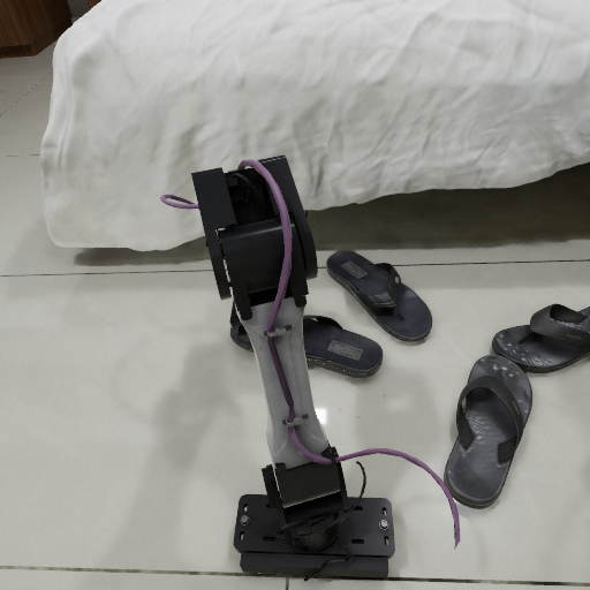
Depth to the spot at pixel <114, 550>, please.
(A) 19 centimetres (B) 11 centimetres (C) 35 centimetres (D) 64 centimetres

D

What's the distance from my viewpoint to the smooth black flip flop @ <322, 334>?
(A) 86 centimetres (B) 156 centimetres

A

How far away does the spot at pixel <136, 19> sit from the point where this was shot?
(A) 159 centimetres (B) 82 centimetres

B

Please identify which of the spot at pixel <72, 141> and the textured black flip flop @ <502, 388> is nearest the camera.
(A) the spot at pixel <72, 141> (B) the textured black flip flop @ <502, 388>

B

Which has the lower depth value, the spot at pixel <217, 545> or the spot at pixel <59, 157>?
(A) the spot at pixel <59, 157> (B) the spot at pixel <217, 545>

B

